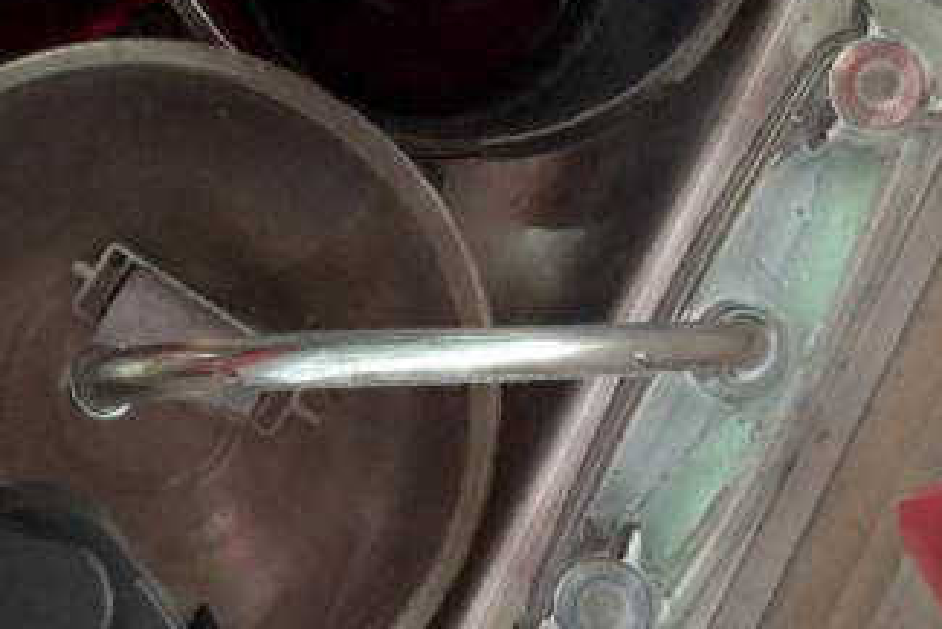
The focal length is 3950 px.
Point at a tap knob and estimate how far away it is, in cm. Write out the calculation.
Pixel: (870, 91)
Edge pixels: (813, 150), (915, 54)
Size in pixels = sqrt((915 - 813)^2 + (150 - 54)^2) = 140 px
Physical size: about 5.0 cm
Depth = focal length * physical size / size in pixels = 3950 * 5.0 / 140 = 141.1 cm
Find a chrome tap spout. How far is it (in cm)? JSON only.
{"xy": [381, 352], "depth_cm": 124.7}
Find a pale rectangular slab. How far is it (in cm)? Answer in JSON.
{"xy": [134, 300], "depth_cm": 156.6}
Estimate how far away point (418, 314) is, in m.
1.54
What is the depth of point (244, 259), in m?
1.58
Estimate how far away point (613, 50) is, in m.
1.53
